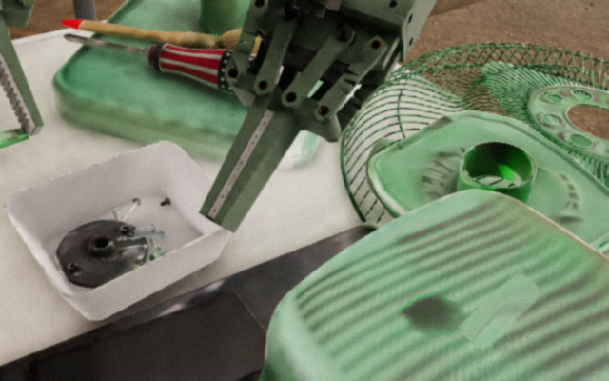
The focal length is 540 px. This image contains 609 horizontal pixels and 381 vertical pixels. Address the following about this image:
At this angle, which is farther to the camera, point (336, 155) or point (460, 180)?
point (336, 155)

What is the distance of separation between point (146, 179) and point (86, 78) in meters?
0.116

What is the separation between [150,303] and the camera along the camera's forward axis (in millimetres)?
308

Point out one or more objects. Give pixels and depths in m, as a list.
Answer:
- red white blue patterned screwdriver (182, 58): 0.419 m
- white plastic tray (96, 186): 0.337 m
- green wire fan guard (565, 130): 0.383 m

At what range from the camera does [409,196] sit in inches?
13.20

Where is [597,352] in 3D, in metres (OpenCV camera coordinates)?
(0.072, 0.040, 0.134)

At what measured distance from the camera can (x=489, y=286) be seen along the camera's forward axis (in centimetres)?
14.6

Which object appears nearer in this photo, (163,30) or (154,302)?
(154,302)

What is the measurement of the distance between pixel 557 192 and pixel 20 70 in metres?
0.335

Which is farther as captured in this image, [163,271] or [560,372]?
[163,271]

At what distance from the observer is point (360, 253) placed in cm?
15.3

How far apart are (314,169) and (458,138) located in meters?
0.110

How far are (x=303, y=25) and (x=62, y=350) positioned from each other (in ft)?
0.698

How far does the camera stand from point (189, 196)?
35.2cm

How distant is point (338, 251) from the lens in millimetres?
337

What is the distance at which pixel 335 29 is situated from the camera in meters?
0.298

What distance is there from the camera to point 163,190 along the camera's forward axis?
36.9 cm

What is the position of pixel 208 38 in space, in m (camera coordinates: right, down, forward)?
(-0.081, -0.129, 0.462)
